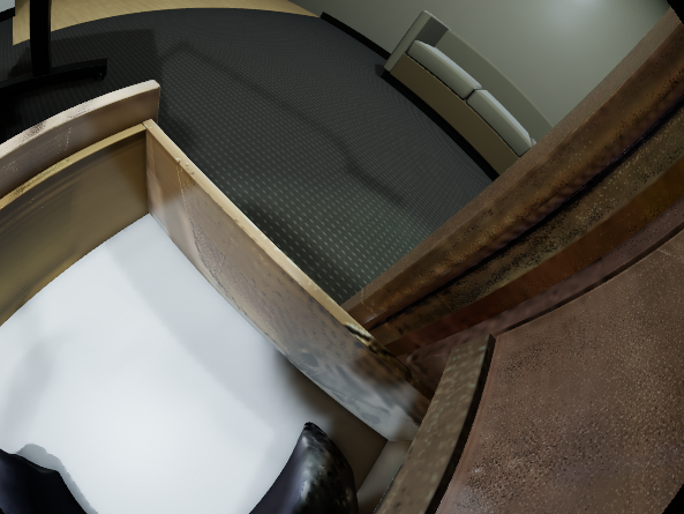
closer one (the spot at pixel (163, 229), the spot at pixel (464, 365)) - the spot at pixel (464, 365)
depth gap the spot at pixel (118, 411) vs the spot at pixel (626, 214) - 7.2 cm
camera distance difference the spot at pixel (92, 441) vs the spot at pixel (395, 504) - 5.7 cm
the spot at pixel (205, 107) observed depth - 91.6 cm
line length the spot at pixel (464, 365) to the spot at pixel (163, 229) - 37.3 cm
